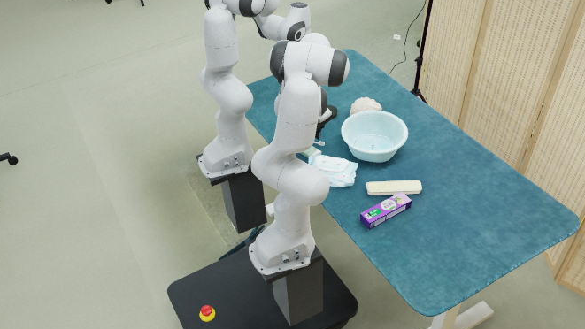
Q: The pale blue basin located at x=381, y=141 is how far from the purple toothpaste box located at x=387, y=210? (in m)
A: approx. 0.40 meters
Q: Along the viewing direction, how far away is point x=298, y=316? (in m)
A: approx. 1.91 meters
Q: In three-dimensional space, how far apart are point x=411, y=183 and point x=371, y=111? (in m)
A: approx. 0.37 meters
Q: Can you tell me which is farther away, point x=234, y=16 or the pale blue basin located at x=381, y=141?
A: the pale blue basin located at x=381, y=141
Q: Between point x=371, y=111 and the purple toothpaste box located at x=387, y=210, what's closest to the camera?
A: the purple toothpaste box located at x=387, y=210
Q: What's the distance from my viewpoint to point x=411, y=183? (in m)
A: approx. 1.91 meters
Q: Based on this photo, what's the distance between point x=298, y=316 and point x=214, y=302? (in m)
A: approx. 0.54 meters
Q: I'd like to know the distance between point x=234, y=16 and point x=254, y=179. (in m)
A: approx. 0.68 meters
